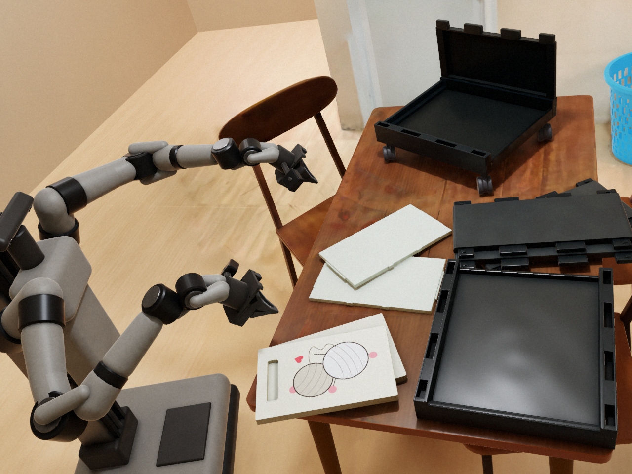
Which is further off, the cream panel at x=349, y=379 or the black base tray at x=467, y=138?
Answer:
the black base tray
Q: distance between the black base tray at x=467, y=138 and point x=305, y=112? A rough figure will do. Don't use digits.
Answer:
two feet
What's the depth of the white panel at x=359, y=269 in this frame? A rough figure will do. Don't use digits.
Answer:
five feet
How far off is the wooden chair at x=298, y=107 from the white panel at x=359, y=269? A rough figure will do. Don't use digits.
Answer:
three feet
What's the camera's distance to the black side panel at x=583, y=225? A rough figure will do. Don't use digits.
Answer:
four feet
